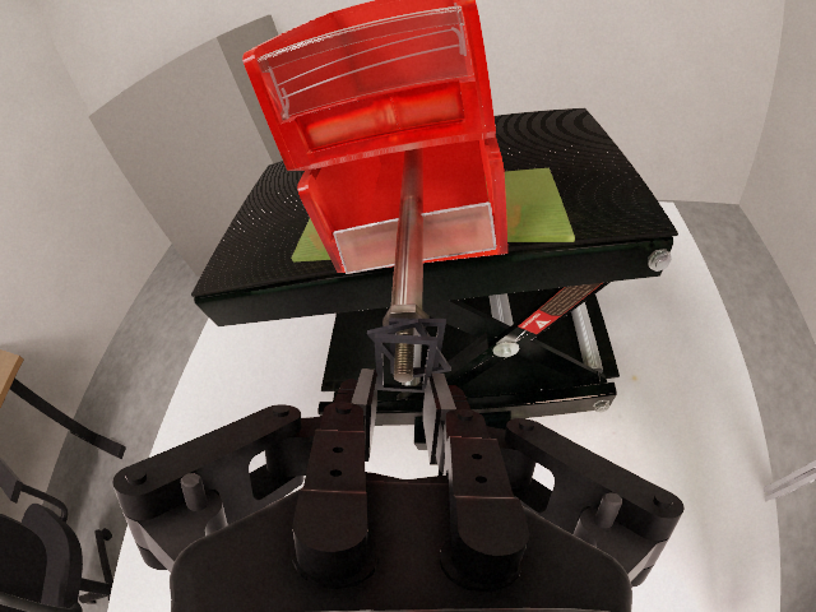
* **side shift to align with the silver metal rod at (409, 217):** Right: 0.5 cm
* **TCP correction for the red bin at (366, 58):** Left: 1.5 cm and up: 14.5 cm
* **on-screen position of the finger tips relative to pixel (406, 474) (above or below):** Above
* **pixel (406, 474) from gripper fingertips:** 32.2 cm
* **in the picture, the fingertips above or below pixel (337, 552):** Above
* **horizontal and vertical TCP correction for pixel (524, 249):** Right: 8.1 cm and up: 5.8 cm
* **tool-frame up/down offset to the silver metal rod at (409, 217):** Up: 7.4 cm
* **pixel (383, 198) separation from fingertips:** 19.9 cm
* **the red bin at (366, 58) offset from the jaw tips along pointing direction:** 1.6 cm
